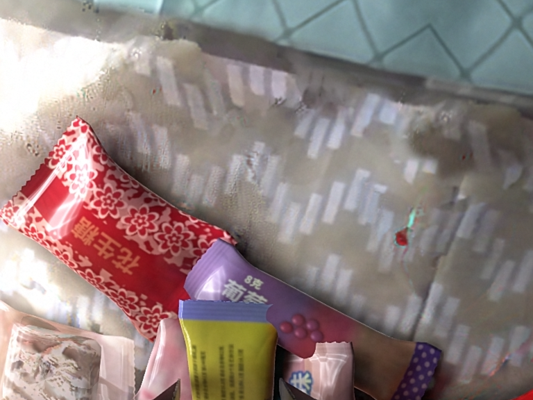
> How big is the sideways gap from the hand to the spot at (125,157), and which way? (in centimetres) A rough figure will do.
My estimate is 4 centimetres to the left.
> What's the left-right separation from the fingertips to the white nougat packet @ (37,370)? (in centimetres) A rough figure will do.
From here, 8 centimetres to the left.
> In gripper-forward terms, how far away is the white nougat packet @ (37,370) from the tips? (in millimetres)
Roughly 17 millimetres.
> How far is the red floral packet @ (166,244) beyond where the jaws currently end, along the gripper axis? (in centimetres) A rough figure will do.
Estimated 1 centimetre.
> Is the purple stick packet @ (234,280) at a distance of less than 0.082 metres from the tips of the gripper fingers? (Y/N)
Y
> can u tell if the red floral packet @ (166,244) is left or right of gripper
left
